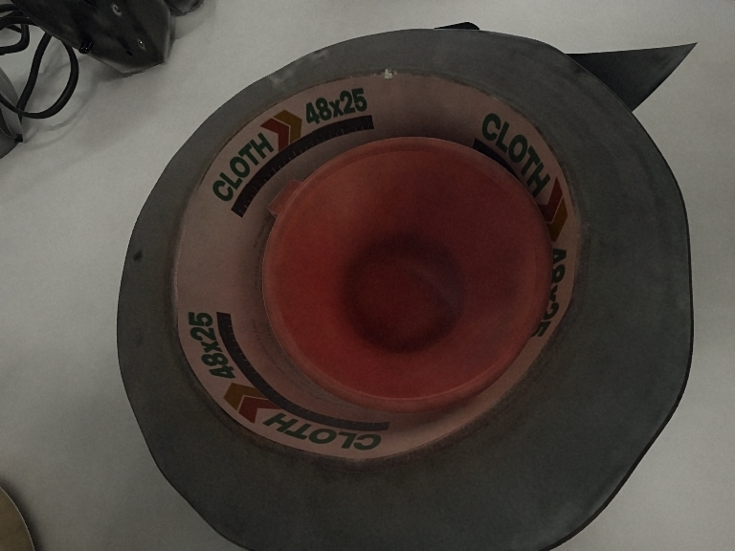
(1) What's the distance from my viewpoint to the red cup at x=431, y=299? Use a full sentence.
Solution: The red cup at x=431, y=299 has a depth from the camera of 0.081 m.
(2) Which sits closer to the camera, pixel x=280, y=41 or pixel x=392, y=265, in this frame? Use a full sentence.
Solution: In this photo, of pixel x=280, y=41 and pixel x=392, y=265, the one closer to the camera is pixel x=392, y=265.
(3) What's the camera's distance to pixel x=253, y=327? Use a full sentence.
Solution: From where the picture was taken, pixel x=253, y=327 is about 0.064 m away.
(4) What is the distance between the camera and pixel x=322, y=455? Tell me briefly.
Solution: The distance between the lens and pixel x=322, y=455 is 0.032 m.
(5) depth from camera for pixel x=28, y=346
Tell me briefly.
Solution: The camera depth at pixel x=28, y=346 is 0.116 m.
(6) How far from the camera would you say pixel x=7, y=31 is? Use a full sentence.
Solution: In this image, the depth of pixel x=7, y=31 is roughly 0.258 m.
